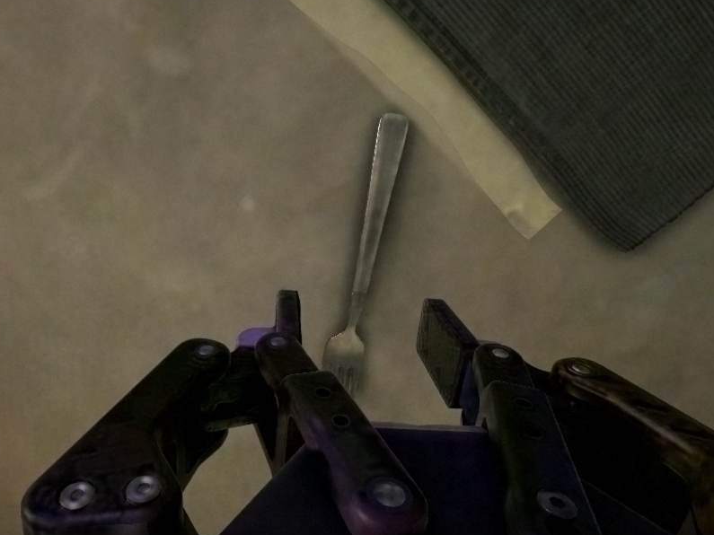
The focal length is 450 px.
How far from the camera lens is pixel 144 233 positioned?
0.822 ft

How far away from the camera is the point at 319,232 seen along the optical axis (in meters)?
0.267

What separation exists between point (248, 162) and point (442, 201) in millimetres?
114

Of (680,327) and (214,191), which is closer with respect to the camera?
(214,191)

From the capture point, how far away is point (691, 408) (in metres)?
0.347

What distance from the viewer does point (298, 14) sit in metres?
0.229

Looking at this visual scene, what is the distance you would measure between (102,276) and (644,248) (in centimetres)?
32.8

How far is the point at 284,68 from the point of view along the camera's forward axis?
236mm

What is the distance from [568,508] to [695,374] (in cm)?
32.6

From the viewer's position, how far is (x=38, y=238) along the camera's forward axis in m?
0.241

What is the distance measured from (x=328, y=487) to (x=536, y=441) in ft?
0.130

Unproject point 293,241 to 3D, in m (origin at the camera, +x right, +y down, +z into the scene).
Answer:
(-0.040, -0.015, 0.266)

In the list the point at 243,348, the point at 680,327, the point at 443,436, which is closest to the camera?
the point at 443,436

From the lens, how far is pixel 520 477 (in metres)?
0.080

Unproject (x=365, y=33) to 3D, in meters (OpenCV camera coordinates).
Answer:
(0.002, -0.121, 0.237)

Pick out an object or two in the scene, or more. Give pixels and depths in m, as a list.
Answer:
- fork (341,347): 0.291 m

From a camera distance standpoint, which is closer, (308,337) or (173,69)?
(173,69)

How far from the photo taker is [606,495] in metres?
0.088
